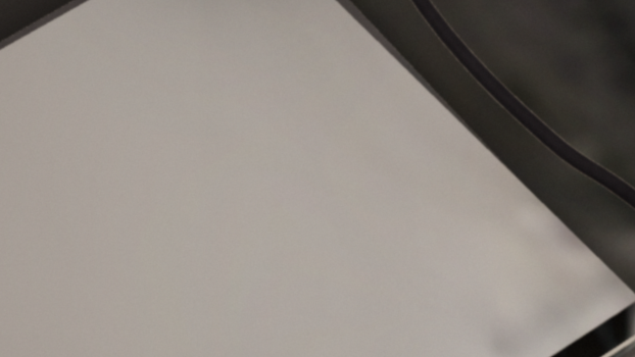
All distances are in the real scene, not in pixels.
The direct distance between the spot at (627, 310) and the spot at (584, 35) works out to 7.7 centimetres.
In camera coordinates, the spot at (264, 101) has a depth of 61.5 centimetres.
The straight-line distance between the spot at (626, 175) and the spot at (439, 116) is 4.2 centimetres.
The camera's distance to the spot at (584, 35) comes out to 64.6 centimetres.
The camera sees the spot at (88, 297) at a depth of 59.0 centimetres.
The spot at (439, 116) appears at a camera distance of 61.5 centimetres.
